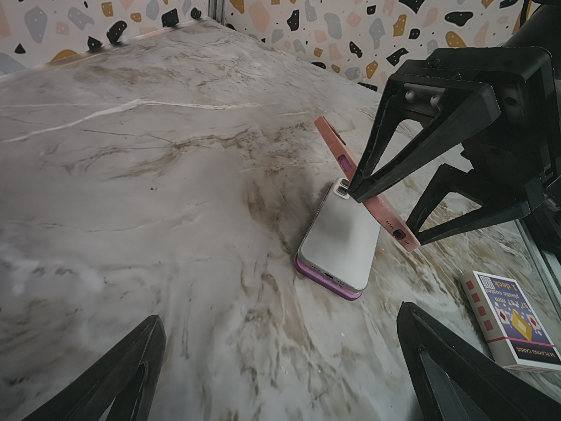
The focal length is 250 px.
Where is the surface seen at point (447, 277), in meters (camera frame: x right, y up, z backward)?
(0.193, -0.078, -0.285)

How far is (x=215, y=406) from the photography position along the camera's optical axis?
0.159 metres

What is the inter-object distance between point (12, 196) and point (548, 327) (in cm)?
55.7

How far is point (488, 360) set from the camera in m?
0.066

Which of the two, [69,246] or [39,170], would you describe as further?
[39,170]

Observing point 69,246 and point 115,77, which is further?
point 115,77

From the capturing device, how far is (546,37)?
132mm

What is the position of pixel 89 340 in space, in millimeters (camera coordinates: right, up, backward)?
(-126, -85, -163)

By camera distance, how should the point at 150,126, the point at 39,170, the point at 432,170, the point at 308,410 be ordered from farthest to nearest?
the point at 432,170
the point at 150,126
the point at 39,170
the point at 308,410

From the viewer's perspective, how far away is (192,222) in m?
0.239

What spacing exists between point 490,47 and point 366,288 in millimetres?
202

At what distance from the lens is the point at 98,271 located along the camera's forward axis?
0.622 feet

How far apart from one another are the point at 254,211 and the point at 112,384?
20.7cm

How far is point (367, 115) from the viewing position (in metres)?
0.504

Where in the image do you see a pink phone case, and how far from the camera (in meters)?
(383, 211), 0.152 meters

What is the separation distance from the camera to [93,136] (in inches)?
10.77

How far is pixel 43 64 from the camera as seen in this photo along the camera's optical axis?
0.334 m
